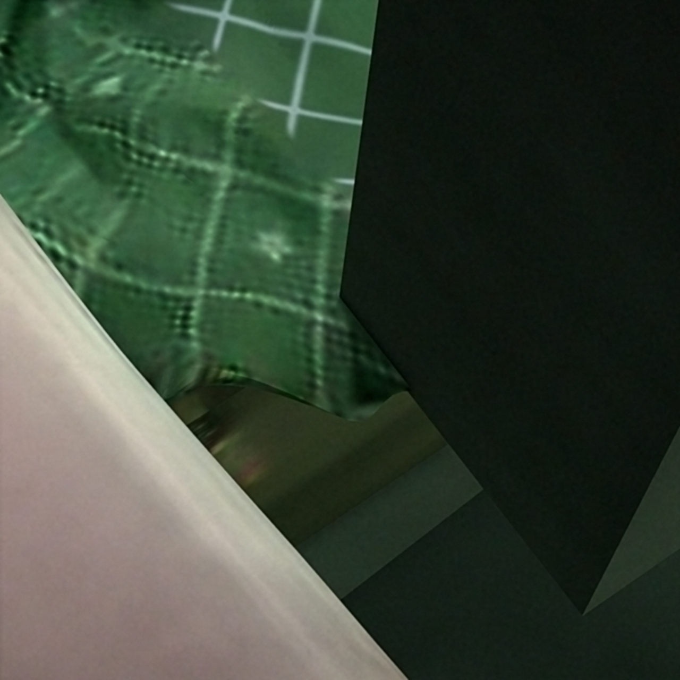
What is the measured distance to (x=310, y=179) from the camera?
2.582ft

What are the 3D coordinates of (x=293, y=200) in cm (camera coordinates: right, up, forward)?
(-1.7, 5.2, 77.9)

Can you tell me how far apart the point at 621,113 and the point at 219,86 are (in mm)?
329

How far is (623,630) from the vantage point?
0.906 metres

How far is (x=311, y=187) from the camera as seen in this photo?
78.3 centimetres

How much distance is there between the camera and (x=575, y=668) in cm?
89.7

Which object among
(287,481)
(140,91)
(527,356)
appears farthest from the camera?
(287,481)

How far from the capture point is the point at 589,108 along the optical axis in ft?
1.667

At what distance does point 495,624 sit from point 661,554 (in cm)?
21.3

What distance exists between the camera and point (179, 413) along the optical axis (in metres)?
0.829

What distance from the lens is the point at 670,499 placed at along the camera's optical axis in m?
0.632

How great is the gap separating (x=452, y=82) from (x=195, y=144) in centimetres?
23.9

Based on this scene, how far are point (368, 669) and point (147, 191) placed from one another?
0.481 metres

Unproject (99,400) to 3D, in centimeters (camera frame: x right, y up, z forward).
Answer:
(-3.7, -0.9, 32.7)

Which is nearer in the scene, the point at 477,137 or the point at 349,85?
the point at 477,137

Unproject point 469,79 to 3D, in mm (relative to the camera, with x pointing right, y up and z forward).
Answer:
(34, 69, 557)

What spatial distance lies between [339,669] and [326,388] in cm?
41.5

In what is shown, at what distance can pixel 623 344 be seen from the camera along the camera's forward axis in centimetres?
56.1

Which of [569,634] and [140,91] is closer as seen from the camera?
[140,91]

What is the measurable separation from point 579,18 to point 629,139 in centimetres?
3.2

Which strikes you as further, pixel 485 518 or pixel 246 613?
pixel 485 518

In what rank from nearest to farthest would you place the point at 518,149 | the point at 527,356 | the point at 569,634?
the point at 518,149
the point at 527,356
the point at 569,634

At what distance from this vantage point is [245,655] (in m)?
0.311
